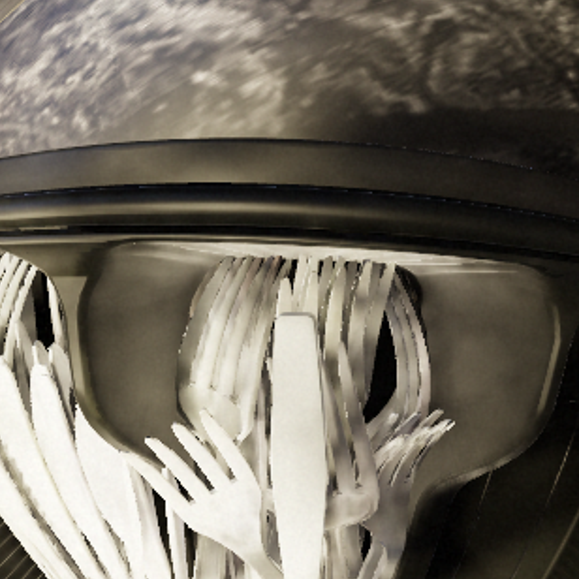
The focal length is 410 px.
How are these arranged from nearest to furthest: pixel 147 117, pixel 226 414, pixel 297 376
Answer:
pixel 297 376 < pixel 226 414 < pixel 147 117

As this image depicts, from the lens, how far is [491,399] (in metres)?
0.08

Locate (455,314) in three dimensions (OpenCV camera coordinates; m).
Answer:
(0.044, 0.006, 0.101)

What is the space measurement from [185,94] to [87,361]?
3.81 inches

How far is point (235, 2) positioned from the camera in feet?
0.38

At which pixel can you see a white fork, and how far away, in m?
(296, 375), 0.075 m

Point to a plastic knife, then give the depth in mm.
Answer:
(83, 502), 104 mm

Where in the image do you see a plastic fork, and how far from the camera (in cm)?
[397, 495], 11.8 cm

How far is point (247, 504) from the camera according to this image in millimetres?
108

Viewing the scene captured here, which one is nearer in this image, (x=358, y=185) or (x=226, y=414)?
(x=358, y=185)

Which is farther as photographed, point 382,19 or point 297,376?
point 382,19

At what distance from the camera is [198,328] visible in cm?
10.8

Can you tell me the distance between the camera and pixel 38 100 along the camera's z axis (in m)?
0.12

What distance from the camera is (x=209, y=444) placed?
111 millimetres

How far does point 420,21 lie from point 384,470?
0.15 m

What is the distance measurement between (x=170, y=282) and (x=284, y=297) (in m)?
0.03

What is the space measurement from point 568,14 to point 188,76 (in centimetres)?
14.8

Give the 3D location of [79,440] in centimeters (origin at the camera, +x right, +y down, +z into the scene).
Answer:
(-5.7, 4.0, 9.4)

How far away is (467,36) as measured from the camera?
11.4cm

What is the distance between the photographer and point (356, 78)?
0.12 metres
